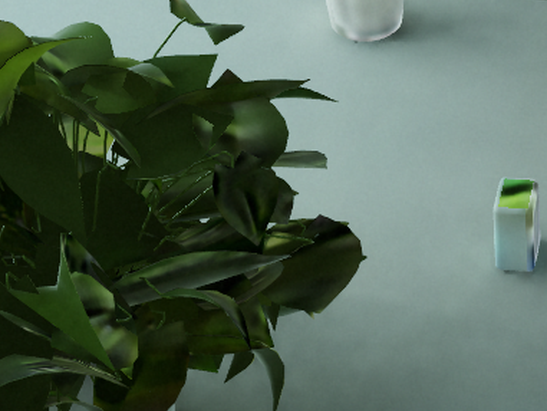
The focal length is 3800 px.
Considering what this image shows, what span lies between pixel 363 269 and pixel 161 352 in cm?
34.2

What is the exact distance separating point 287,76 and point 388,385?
408 mm

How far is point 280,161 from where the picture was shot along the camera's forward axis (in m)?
2.71

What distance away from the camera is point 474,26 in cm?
318.0

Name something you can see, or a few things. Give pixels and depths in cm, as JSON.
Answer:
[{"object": "small white box", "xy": [523, 247], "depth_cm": 289.9}]

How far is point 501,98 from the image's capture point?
309.6 centimetres

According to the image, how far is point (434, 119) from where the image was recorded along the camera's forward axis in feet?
10.10

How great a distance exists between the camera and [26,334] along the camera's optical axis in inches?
100.53

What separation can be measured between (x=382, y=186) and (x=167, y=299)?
1.331 ft

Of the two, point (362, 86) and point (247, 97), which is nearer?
point (247, 97)

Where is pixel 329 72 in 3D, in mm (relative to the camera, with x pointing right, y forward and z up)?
(46, 3141, 110)

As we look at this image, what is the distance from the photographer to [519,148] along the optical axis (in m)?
3.04

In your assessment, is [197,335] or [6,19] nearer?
[197,335]

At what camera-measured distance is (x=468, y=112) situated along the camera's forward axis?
3084mm

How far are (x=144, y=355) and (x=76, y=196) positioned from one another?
12.6 centimetres

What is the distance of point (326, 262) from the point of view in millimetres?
2766

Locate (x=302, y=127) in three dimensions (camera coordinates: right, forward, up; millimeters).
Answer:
(23, 3083, 64)
